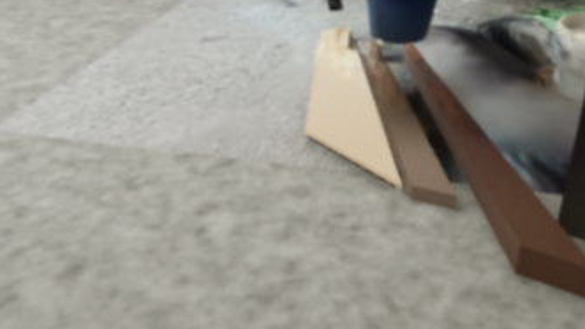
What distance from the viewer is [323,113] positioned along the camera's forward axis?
2.052 m

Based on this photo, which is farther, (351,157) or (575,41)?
(575,41)

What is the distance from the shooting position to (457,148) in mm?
1827

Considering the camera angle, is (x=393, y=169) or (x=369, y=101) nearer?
(x=393, y=169)

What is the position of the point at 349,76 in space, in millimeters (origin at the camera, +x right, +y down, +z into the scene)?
(210, -327, 2300)

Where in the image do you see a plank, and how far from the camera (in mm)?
[478,155], 1706 mm

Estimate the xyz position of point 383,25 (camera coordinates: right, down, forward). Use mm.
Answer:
(391, -608, 2680)

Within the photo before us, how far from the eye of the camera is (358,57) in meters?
2.458

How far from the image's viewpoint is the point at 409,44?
2453 millimetres

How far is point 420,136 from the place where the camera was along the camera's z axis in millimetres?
1891

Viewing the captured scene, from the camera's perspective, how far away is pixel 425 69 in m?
2.237

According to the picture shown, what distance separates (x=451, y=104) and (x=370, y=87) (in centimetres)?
38.2

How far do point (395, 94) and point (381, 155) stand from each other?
0.424 meters

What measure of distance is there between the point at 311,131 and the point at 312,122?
0.192 ft

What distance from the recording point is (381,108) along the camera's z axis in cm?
207.3

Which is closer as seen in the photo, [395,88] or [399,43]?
[395,88]

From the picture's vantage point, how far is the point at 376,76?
2.289 meters

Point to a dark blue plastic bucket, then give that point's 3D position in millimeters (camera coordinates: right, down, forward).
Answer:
[390, 11], at (414, -657, 2626)

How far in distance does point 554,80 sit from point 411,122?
722mm
